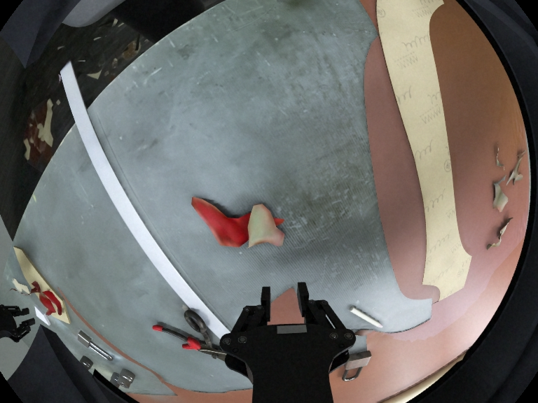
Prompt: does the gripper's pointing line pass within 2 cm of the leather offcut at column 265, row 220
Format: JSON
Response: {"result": false}

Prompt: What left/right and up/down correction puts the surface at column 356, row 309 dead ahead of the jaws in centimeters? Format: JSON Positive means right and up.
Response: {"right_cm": 11.3, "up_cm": -9.4}

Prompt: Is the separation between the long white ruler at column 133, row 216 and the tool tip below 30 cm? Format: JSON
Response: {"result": true}

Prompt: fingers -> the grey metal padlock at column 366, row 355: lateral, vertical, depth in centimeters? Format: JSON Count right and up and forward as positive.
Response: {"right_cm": 16.3, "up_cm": -22.2, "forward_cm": 5.4}

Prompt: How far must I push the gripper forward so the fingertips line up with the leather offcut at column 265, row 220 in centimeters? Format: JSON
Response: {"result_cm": 5.4}

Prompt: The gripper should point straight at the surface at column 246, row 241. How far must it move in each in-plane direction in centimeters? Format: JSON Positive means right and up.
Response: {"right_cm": -4.0, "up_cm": 2.1}

